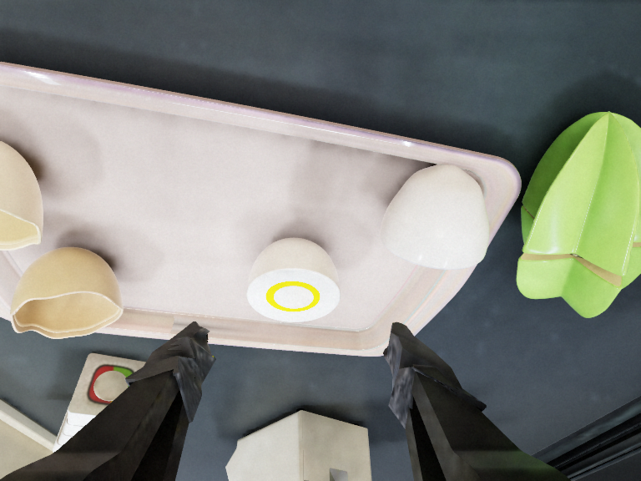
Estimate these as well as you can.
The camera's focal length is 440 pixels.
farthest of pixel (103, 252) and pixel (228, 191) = pixel (103, 252)
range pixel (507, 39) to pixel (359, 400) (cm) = 27.8
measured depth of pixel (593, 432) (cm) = 40.8
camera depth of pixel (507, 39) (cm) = 13.1
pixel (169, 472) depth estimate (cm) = 12.4
